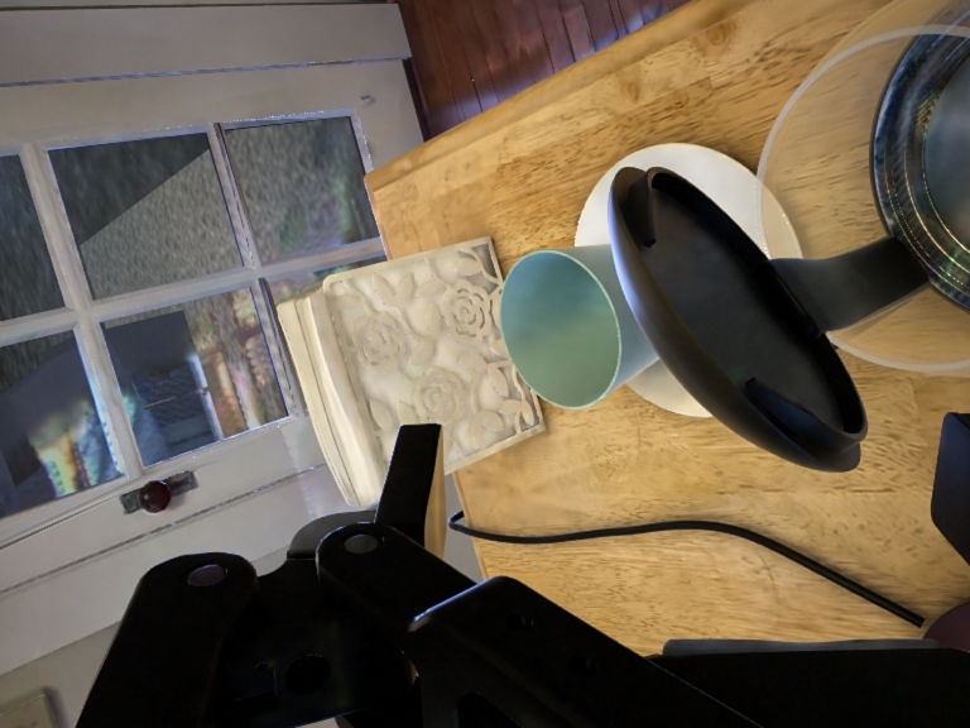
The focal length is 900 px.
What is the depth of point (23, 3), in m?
1.581
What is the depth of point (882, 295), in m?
0.386
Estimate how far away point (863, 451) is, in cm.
51.9
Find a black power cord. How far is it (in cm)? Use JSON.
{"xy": [869, 594], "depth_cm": 52.9}
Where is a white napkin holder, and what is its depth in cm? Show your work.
Position in the image: (493, 421)
Edge pixels: (392, 259), (454, 471)
Span in the image = √((454 − 392)² + (471 − 259)²) = 221 px
Physical span ≈ 15.7 cm
Distance from the camera = focal length × physical span ÷ span in the image = 900 × 15.7 ÷ 221 = 63.9 cm
